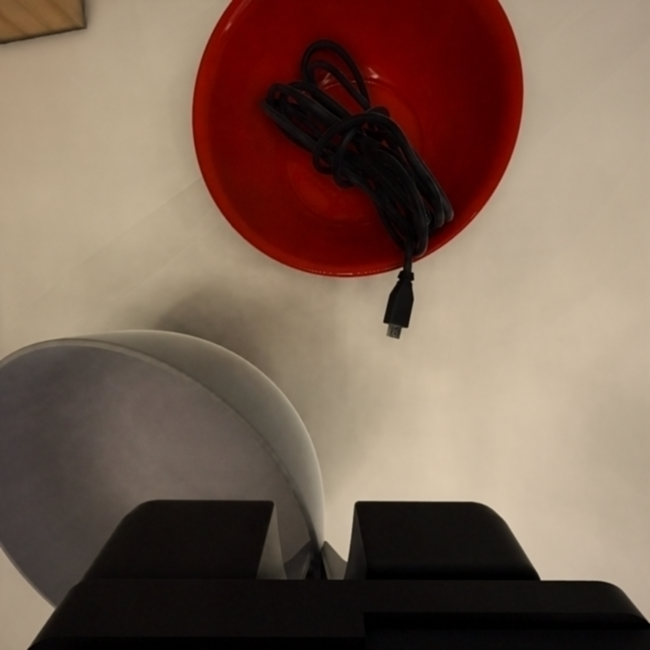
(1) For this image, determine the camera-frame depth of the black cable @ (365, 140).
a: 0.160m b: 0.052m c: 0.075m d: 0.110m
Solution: a: 0.160m
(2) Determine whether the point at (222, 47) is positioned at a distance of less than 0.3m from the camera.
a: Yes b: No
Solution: a: Yes
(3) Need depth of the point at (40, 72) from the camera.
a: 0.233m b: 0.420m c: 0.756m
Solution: a: 0.233m
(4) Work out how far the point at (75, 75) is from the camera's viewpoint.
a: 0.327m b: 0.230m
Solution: b: 0.230m
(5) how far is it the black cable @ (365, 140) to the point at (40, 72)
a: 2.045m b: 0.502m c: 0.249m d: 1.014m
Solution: c: 0.249m
